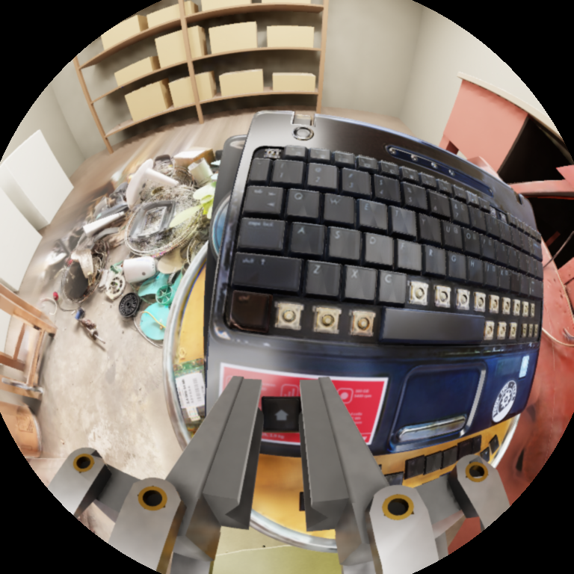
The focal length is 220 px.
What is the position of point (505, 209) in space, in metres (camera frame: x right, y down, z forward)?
(0.181, -0.064, 0.104)

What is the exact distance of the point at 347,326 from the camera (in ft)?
0.33

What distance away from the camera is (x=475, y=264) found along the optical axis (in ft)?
0.32

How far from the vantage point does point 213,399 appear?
0.315ft

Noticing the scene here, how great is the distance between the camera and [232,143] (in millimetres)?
135

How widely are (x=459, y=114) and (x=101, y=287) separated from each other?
1.67 m

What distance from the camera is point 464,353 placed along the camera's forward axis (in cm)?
9.6

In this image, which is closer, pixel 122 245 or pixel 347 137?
pixel 347 137

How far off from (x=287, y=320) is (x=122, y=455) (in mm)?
927

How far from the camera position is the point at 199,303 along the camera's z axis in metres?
0.17

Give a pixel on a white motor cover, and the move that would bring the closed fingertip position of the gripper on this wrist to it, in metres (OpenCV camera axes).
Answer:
[143,271], offset (-0.566, -0.109, 0.646)

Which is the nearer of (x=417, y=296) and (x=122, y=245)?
(x=417, y=296)

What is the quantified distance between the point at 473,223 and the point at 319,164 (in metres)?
0.11

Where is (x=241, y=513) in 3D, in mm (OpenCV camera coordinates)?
(-12, 58, 33)

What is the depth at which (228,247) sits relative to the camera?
102 mm

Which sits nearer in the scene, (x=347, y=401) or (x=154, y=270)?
(x=347, y=401)

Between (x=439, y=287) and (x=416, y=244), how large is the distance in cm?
2.8

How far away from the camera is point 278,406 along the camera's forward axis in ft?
0.27
